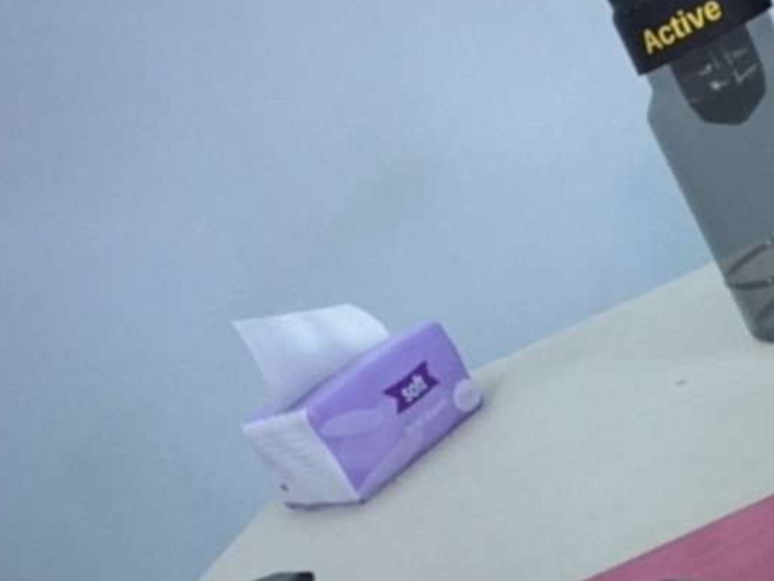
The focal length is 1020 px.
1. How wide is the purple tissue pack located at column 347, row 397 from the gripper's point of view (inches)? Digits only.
5.7
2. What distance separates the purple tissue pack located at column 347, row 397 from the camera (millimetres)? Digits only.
592
